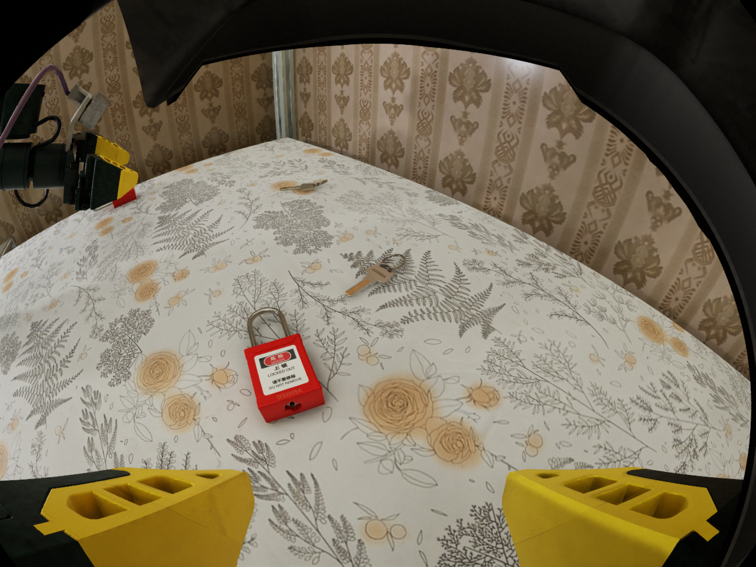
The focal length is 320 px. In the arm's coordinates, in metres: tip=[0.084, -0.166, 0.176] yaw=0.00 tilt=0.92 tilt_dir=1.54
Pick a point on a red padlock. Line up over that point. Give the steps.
Red padlock: at (279, 364)
Where the gripper would land: (372, 526)
Error right in the image ≈ -0.057 m
Error up in the image ≈ 0.087 m
Image right, in the arm's axes = (cos(yaw), sin(yaw)) = (cos(0.00), sin(0.00)) = (1.000, 0.000)
Image up, in the arm's axes = (-sin(yaw), cos(yaw)) = (0.000, 1.000)
Move = error right · image right + error up · image up = -0.057 · (1.000, 0.000) + 0.087 · (0.000, 1.000) = (-0.057, 0.087) m
New position = tip + move = (0.084, -0.166) + (-0.057, 0.087) = (0.027, -0.079) m
Length of the move = √((-0.057)² + 0.087²) = 0.104 m
Lined up before moving (within 0.02 m)? 0.104 ≥ 0.02, so no
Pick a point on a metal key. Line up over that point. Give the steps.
Metal key: at (376, 270)
Where the gripper would land: (372, 526)
Error right in the image ≈ 0.001 m
Error up in the image ≈ 0.203 m
Image right, in the arm's axes = (cos(yaw), sin(yaw)) = (cos(0.00), sin(0.00)) = (1.000, 0.000)
Image up, in the arm's axes = (-sin(yaw), cos(yaw)) = (0.000, 1.000)
Move = error right · image right + error up · image up = 0.001 · (1.000, 0.000) + 0.203 · (0.000, 1.000) = (0.001, 0.203) m
New position = tip + move = (0.084, -0.166) + (0.001, 0.203) = (0.085, 0.037) m
Length of the move = √(0.001² + 0.203²) = 0.203 m
Lined up before moving (within 0.02 m)? 0.203 ≥ 0.02, so no
